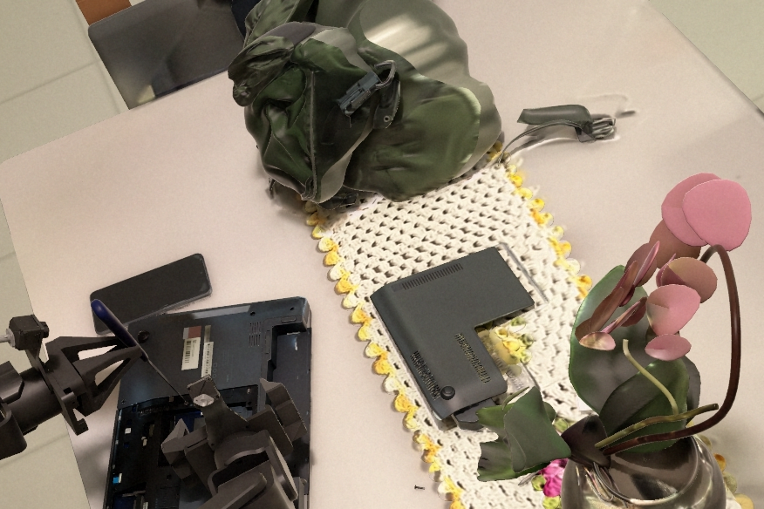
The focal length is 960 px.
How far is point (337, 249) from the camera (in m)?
1.29
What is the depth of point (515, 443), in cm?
76.4
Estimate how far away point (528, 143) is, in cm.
134.5
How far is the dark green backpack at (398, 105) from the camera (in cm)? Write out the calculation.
Physical size: about 33.6 cm
Edge pixels: (238, 105), (495, 105)
Apparent size = 495 - 238 = 257 px
Distance from the camera = focal length * physical size / apparent size = 960 * 33.6 / 257 = 125.5 cm
